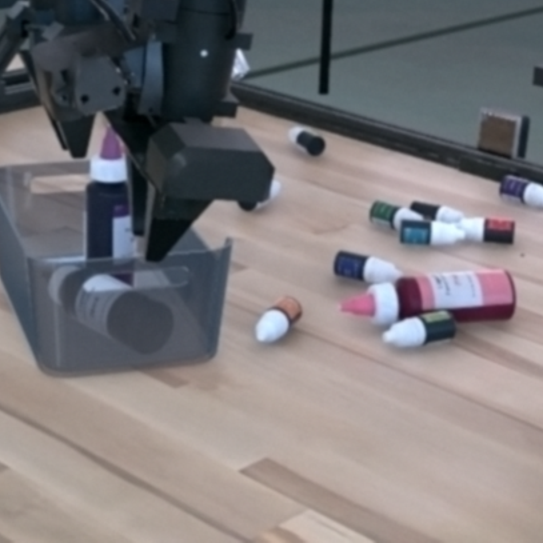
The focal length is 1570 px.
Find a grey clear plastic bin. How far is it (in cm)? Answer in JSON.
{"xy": [28, 274], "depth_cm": 93.7}
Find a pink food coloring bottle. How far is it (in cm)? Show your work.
Pixel: (480, 294)
Edges: (397, 302), (516, 294)
Apparent size = √((516 - 397)² + (302 - 294)²) = 119 px
Physical size ≈ 8.1 cm
Distance from the camera = focal length × physical size / apparent size = 1570 × 8.1 / 119 = 106.9 cm
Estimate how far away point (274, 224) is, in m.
1.236
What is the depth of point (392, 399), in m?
0.944
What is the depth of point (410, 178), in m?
1.363
